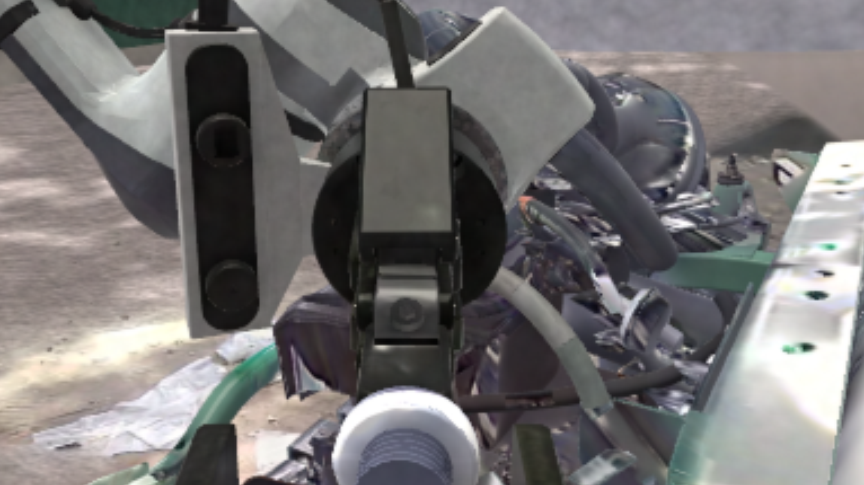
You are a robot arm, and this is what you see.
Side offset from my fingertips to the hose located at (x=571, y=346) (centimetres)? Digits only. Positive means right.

9.5

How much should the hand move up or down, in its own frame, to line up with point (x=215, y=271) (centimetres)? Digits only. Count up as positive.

-2.9

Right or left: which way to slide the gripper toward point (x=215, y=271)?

left

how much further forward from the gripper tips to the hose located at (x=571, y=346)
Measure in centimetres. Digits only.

24.2

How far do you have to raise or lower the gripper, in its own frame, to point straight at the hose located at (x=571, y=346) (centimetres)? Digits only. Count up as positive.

-10.1

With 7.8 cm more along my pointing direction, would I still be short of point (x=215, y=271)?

yes

